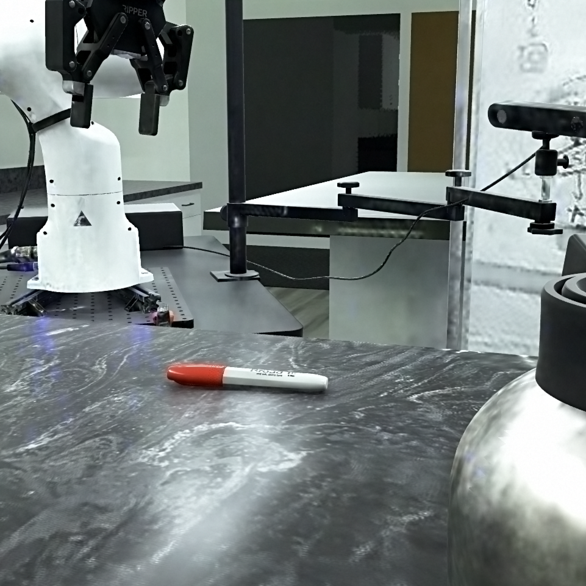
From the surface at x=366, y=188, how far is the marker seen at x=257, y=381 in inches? 81.1
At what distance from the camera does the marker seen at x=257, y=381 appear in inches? 27.9
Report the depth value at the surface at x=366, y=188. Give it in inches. 106.7
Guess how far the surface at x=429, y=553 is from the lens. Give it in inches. 17.5
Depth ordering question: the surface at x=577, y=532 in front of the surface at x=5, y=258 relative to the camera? Yes.
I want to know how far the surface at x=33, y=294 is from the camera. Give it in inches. 49.4
